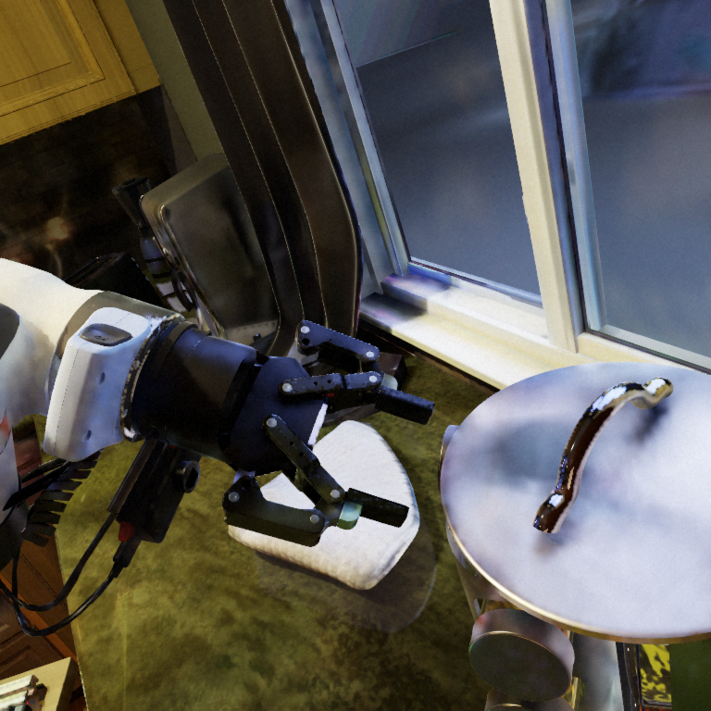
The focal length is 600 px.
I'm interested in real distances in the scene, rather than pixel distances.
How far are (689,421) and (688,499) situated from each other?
0.163 feet

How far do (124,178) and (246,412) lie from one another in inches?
69.30

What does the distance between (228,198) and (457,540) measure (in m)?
0.94

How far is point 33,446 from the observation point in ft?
4.60

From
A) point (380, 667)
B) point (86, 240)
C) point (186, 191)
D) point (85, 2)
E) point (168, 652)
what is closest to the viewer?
point (380, 667)

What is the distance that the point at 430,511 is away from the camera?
74.5 centimetres

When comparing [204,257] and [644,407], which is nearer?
[644,407]

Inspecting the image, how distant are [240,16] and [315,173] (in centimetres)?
21.5

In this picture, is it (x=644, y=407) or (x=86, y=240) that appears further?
(x=86, y=240)

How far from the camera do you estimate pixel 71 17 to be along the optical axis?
137.6 cm

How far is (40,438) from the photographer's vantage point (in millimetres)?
1231

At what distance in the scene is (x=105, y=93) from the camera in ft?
4.78

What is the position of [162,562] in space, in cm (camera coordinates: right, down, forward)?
(-26.1, 28.0, 81.7)

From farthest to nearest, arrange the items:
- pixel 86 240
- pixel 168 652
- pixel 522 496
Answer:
pixel 86 240 → pixel 168 652 → pixel 522 496

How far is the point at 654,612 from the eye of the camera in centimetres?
22.9

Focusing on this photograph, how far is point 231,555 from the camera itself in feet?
2.58

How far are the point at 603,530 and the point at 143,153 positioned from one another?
1944mm

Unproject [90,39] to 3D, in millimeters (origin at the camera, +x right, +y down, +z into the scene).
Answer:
(-618, -736, 1406)

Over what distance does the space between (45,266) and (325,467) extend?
147.4cm

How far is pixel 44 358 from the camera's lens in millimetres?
343

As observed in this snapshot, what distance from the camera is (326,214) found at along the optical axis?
891 millimetres

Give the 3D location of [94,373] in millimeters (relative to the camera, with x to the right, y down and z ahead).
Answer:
(-130, 9, 301)

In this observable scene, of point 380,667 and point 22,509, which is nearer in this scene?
point 22,509
